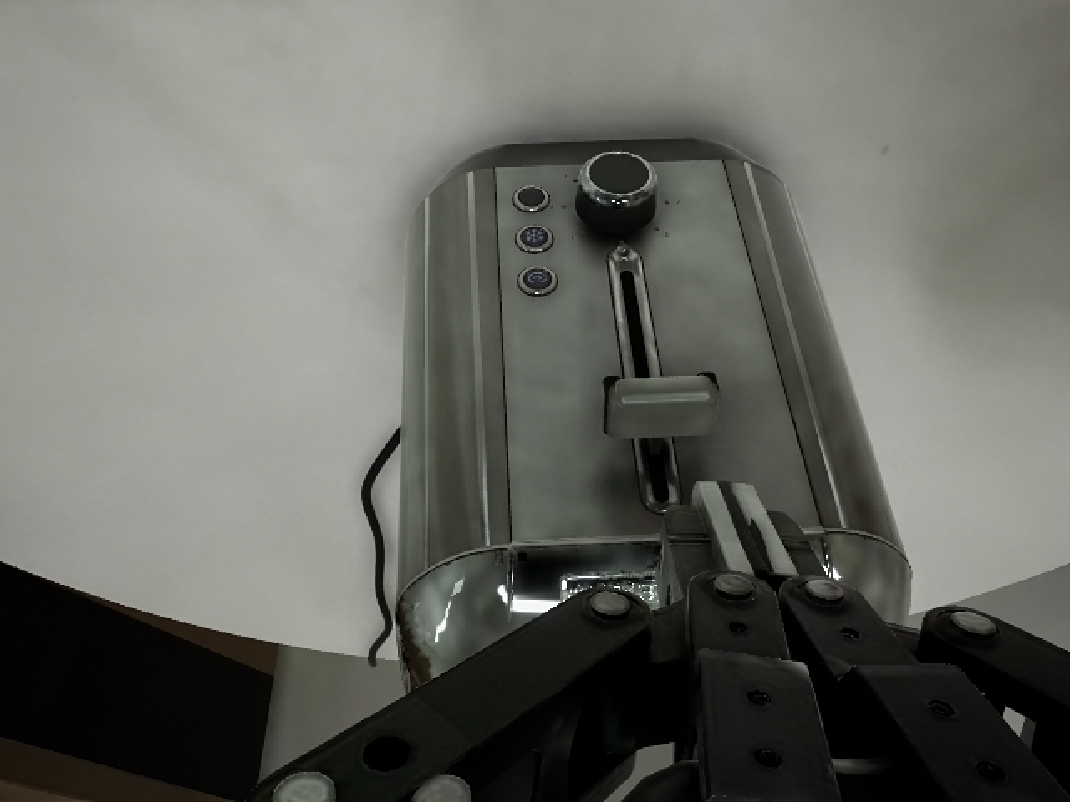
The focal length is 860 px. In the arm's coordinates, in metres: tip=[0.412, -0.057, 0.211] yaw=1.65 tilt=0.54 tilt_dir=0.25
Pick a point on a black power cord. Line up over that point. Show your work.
Black power cord: pixel (382, 602)
Where the gripper would land: (606, 41)
Error right in the image ~ -0.116 m
Error up in the image ~ -0.364 m
Image right, in the arm's axes = (cos(yaw), sin(yaw)) = (cos(1.65), sin(1.65)) = (-0.079, 0.997)
Image up, in the arm's axes = (-sin(yaw), cos(yaw)) = (-0.997, -0.079)
Move = error right * image right + error up * image up = -0.116 * (-0.079, 0.997) + (-0.364) * (-0.997, -0.079) = (0.372, -0.087) m
Goal = tip + move = (0.412, -0.057) + (0.372, -0.087) = (0.784, -0.144) m
Distance to move = sqrt(0.372**2 + (-0.087)**2) = 0.382 m
Already lined up (within 0.02 m)? 0.382 >= 0.02, so no
